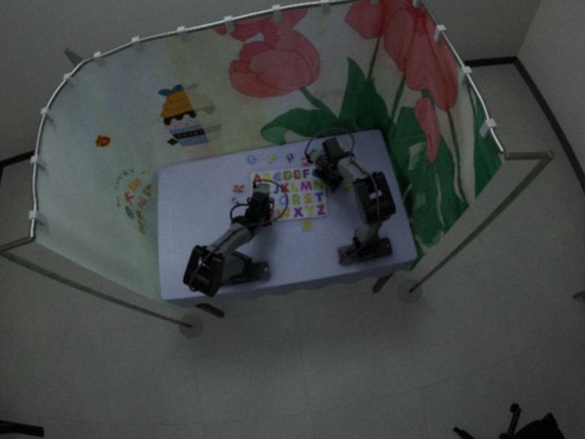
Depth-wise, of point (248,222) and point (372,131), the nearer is point (248,222).
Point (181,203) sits 1.51m from the camera.
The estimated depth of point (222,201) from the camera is 1.50m.
